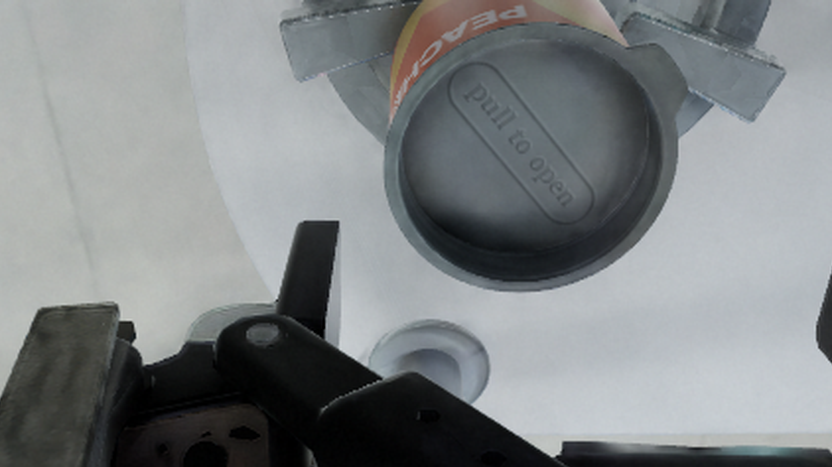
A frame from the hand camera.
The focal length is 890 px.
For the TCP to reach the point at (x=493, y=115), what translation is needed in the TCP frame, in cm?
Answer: Left: 1.0 centimeters, up: 1.1 centimeters, forward: 5.0 centimeters
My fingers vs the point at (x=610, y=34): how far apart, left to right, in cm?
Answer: Right: 1.4 centimeters
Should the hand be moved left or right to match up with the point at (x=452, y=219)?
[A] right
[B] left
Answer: B
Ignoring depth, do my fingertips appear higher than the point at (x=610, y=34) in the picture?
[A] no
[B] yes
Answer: A
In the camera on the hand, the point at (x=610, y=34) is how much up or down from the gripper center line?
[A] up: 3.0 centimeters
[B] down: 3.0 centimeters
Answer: A
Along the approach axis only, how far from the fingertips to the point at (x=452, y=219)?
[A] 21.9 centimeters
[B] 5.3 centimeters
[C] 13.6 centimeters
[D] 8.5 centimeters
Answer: B
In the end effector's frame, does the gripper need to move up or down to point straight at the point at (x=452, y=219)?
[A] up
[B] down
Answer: B
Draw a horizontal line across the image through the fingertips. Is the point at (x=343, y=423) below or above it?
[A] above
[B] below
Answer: B
